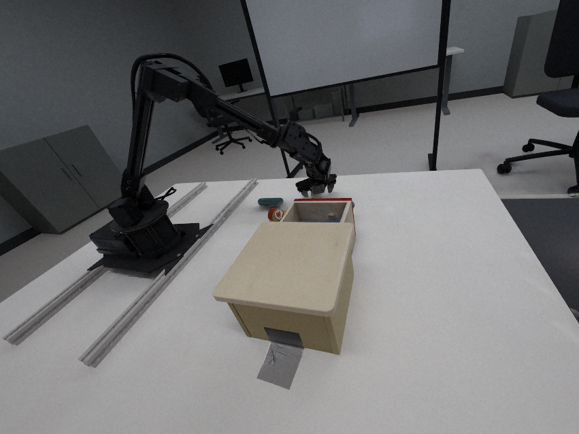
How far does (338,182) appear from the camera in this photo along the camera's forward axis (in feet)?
2.252

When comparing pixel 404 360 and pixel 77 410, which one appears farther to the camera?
pixel 77 410

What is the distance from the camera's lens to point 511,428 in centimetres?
20.6

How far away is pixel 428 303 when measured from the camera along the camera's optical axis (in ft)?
1.060

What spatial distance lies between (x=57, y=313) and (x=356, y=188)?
2.278ft

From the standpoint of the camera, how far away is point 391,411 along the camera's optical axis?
241 millimetres

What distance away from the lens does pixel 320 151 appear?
47.6cm

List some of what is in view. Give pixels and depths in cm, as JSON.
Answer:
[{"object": "wooden drawer box", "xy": [312, 297], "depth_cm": 25.5}]

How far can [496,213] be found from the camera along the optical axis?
0.429 meters

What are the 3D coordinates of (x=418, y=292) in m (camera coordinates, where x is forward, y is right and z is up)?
(0.340, 0.188, -0.110)

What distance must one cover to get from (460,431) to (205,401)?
0.899ft

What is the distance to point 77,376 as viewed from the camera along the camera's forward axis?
380mm

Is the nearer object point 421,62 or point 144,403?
point 144,403

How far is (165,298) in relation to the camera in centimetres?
47.0

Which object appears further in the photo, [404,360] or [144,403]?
[144,403]

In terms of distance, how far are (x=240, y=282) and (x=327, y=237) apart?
12.7cm

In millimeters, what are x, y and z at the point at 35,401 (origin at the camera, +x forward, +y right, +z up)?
(364, -348, -255)

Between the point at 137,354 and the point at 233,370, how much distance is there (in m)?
0.166
